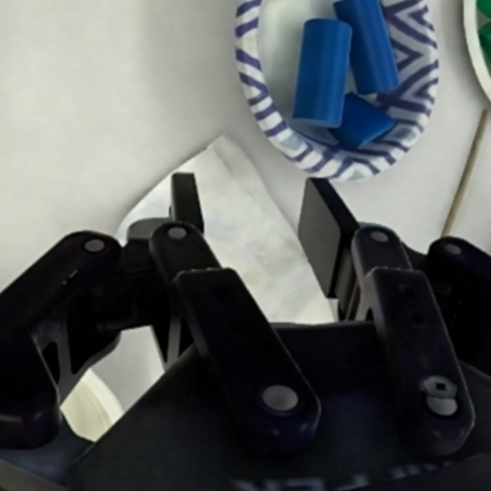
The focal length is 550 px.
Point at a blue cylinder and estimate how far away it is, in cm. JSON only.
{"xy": [369, 77], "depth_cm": 31.0}
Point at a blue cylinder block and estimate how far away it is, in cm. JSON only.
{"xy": [314, 85], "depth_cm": 29.4}
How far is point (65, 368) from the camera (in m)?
0.103
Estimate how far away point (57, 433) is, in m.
0.077
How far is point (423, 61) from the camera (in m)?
0.316
